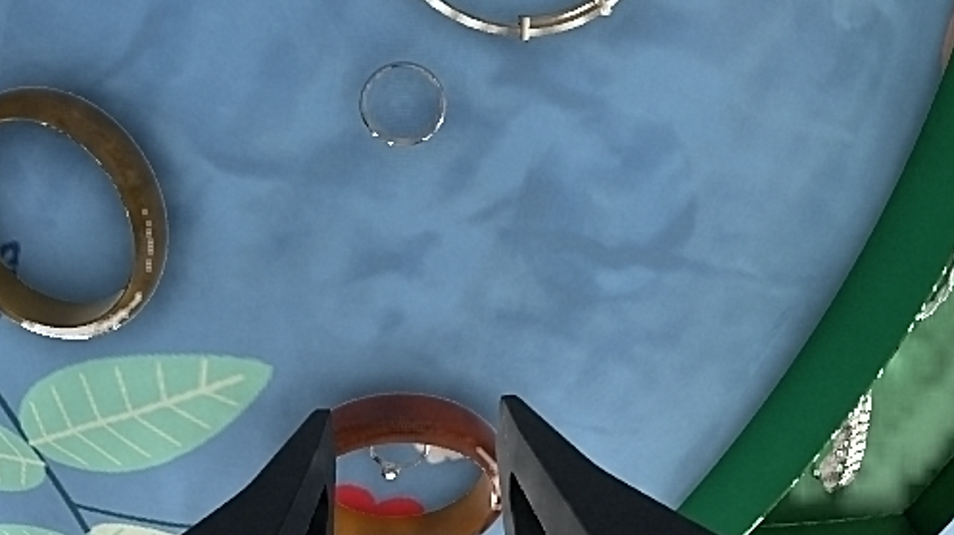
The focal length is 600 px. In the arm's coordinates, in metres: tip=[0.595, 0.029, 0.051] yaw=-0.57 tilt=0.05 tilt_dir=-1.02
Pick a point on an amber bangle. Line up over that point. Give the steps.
Amber bangle: at (363, 428)
Where the gripper would land: (399, 278)
Gap right in the image ≈ -0.012 m
Gap up in the image ≈ -0.039 m
Image right, in the arm's axes = (cos(yaw), sin(yaw)) = (cos(-0.57), sin(-0.57)) = (0.842, -0.540)
Image up, in the arm's axes = (-sin(yaw), cos(yaw)) = (0.540, 0.842)
Move = gap right · image right + gap up · image up = -0.012 · (0.842, -0.540) + (-0.039) · (0.540, 0.842) = (-0.031, -0.026) m
Target = tip + move = (0.595, 0.029) + (-0.031, -0.026) = (0.564, 0.003) m
Distance to move = √((-0.031)² + (-0.026)²) = 0.040 m
Lined up before the move (within 0.02 m)? 0.040 ≥ 0.02, so no
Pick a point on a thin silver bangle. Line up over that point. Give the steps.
Thin silver bangle: at (549, 23)
Where the gripper would land: (399, 278)
Gap right in the image ≈ 0.036 m
Gap up in the image ≈ 0.067 m
Image right, in the arm's axes = (cos(yaw), sin(yaw)) = (cos(-0.57), sin(-0.57)) = (0.842, -0.540)
Image up, in the arm's axes = (-sin(yaw), cos(yaw)) = (0.540, 0.842)
Move = gap right · image right + gap up · image up = 0.036 · (0.842, -0.540) + 0.067 · (0.540, 0.842) = (0.066, 0.037) m
Target = tip + move = (0.595, 0.029) + (0.066, 0.037) = (0.661, 0.066) m
Distance to move = √(0.066² + 0.037²) = 0.076 m
Lined up before the move (within 0.02 m)? 0.076 ≥ 0.02, so no
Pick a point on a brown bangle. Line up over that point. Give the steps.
Brown bangle: at (60, 313)
Where the gripper would land: (399, 278)
Gap right in the image ≈ -0.100 m
Gap up in the image ≈ -0.007 m
Image right, in the arm's axes = (cos(yaw), sin(yaw)) = (cos(-0.57), sin(-0.57)) = (0.842, -0.540)
Image up, in the arm's axes = (-sin(yaw), cos(yaw)) = (0.540, 0.842)
Move = gap right · image right + gap up · image up = -0.100 · (0.842, -0.540) + (-0.007) · (0.540, 0.842) = (-0.088, 0.048) m
Target = tip + move = (0.595, 0.029) + (-0.088, 0.048) = (0.507, 0.077) m
Distance to move = √((-0.088)² + 0.048²) = 0.100 m
Lined up before the move (within 0.02 m)? 0.100 ≥ 0.02, so no
